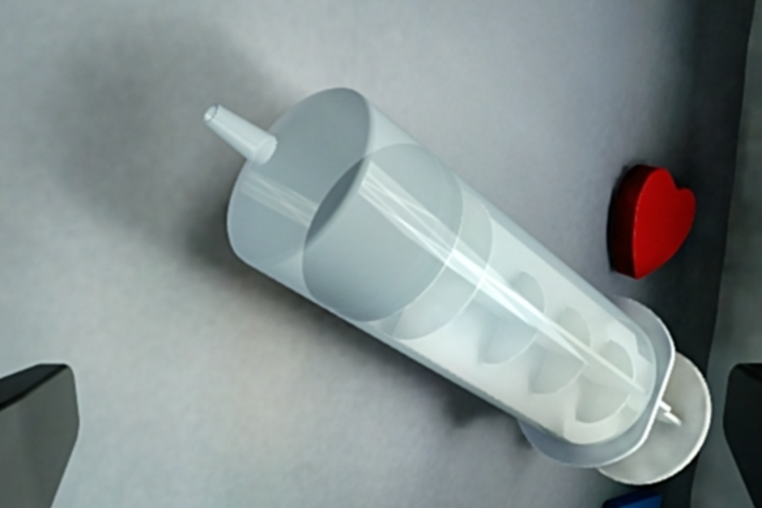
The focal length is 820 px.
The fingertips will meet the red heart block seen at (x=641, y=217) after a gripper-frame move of 0.131 m right, 0.061 m down and 0.310 m forward.
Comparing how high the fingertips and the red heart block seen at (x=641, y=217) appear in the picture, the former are lower.
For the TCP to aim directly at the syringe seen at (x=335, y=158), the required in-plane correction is 0.017 m left and 0.004 m up.
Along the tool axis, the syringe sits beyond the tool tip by 0.146 m.
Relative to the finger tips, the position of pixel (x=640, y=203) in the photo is higher.
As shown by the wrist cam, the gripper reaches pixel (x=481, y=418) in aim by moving down.
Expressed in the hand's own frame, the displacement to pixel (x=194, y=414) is 0.074 m left, 0.101 m down and 0.178 m forward.
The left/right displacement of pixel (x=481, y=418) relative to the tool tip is 0.046 m right.
